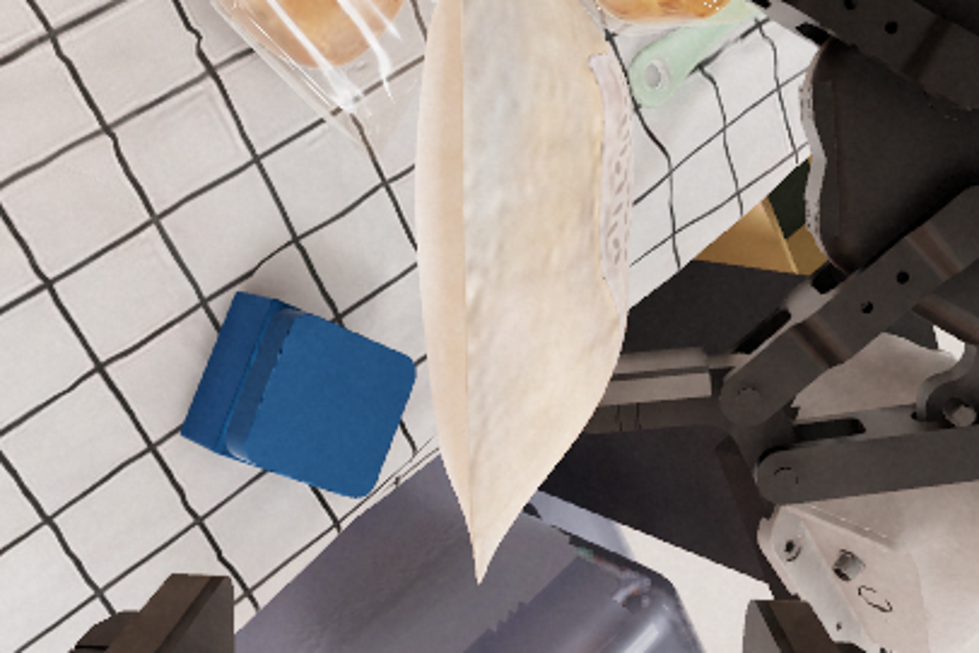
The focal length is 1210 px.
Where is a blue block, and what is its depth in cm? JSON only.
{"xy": [271, 374], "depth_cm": 44.8}
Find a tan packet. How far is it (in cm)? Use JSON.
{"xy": [526, 393], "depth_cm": 19.0}
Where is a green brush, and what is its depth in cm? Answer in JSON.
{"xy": [673, 59], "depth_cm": 60.4}
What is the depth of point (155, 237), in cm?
47.0
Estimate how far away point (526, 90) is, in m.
0.172
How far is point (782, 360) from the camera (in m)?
0.250
